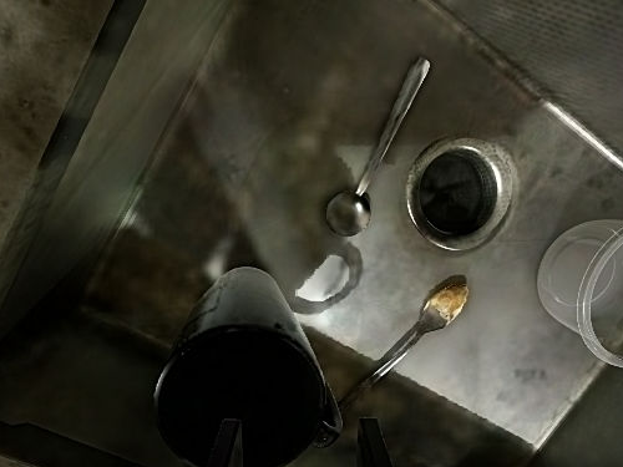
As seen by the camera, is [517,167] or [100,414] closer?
[100,414]

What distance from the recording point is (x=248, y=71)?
30.3 cm

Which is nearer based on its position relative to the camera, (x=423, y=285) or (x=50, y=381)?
(x=50, y=381)

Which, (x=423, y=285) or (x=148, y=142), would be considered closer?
(x=148, y=142)

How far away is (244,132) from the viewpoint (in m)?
0.309

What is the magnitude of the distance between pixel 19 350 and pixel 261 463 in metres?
0.185

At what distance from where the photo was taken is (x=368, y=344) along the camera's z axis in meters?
0.357

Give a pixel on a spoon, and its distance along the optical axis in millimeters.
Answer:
(351, 208), 330 millimeters

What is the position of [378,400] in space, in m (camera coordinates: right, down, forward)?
(0.071, 0.181, 0.368)

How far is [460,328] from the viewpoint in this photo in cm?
37.0

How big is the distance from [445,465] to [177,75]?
1.565 feet

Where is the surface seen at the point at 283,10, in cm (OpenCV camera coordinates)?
(-2.4, -18.0, 30.0)

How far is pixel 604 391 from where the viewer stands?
38.5 centimetres

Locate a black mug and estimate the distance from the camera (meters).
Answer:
(241, 338), 0.305 meters

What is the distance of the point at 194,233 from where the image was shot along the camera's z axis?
1.035 feet

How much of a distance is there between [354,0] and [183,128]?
0.177 metres

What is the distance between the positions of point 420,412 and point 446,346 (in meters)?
0.081

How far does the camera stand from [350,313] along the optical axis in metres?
0.350

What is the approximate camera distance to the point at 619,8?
9.08 inches
